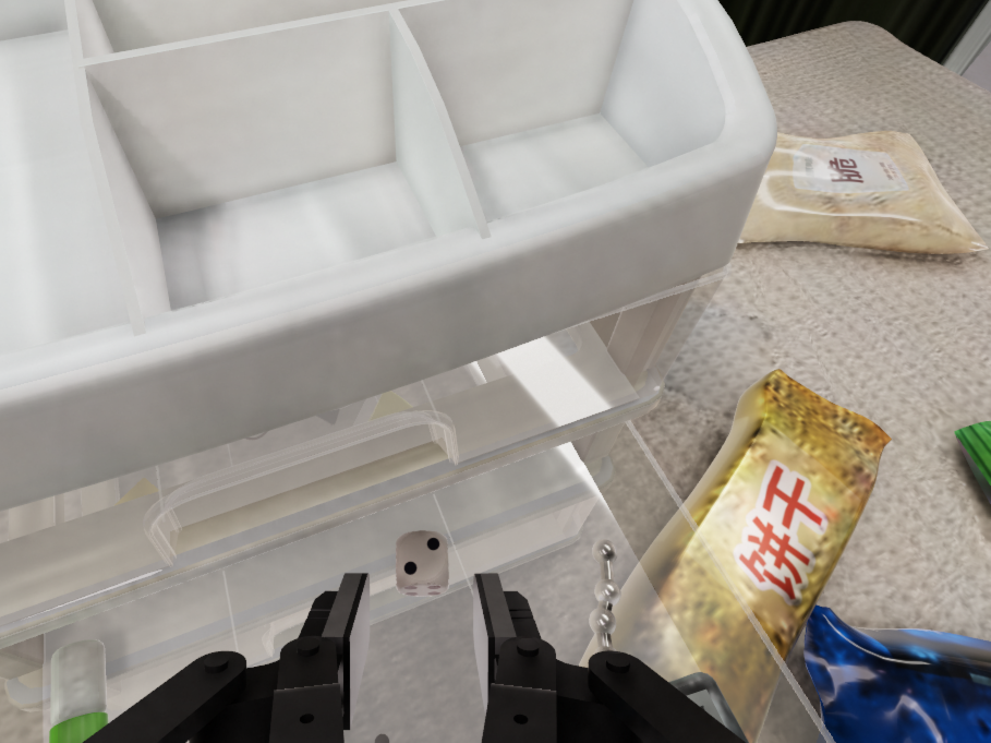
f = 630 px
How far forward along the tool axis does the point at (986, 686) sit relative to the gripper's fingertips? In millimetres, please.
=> Roughly 42 mm ahead of the tips.
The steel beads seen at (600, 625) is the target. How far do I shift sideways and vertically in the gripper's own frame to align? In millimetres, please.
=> Shift 55 mm to the right and 13 mm down.
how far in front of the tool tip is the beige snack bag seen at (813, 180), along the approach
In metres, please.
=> Around 0.235 m to go.
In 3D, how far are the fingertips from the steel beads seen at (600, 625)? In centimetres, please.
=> Around 6.0 cm, I'd say.
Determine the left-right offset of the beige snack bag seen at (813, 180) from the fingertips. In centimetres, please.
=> 24.8 cm to the right or so.
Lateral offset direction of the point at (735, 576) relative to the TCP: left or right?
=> Right.
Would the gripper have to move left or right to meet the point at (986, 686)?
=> The point at (986, 686)? right.
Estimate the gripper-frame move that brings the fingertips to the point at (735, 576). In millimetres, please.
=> Using the gripper's own axes, the move from the fingertips to the point at (735, 576) is 114 mm to the right, 13 mm down and 53 mm forward.
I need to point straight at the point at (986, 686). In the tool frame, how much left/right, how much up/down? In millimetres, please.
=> Aligning the claw with the point at (986, 686) in the gripper's frame takes 196 mm to the right and 47 mm down.
